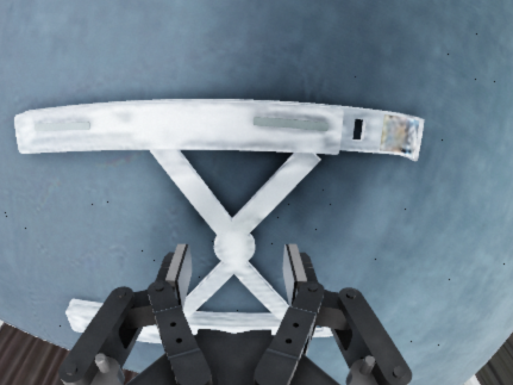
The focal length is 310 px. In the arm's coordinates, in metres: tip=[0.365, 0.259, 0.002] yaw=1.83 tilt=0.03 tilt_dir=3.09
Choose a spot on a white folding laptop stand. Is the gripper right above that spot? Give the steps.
White folding laptop stand: pixel (383, 136)
Where the gripper would land: (237, 236)
Error right in the image ≈ 0.096 m
Error up in the image ≈ 0.072 m
Image right, in the arm's axes = (cos(yaw), sin(yaw)) = (cos(1.83), sin(1.83)) = (-0.256, 0.967)
Image up, in the arm's axes = (-sin(yaw), cos(yaw)) = (-0.967, -0.256)
Move = error right · image right + error up · image up = 0.096 · (-0.256, 0.967) + 0.072 · (-0.967, -0.256) = (-0.094, 0.074) m
Target = tip + move = (0.365, 0.259) + (-0.094, 0.074) = (0.271, 0.333) m
Distance to move = √((-0.094)² + 0.074²) = 0.120 m
Lined up (within 0.02 m)? 0.120 ≥ 0.02, so no
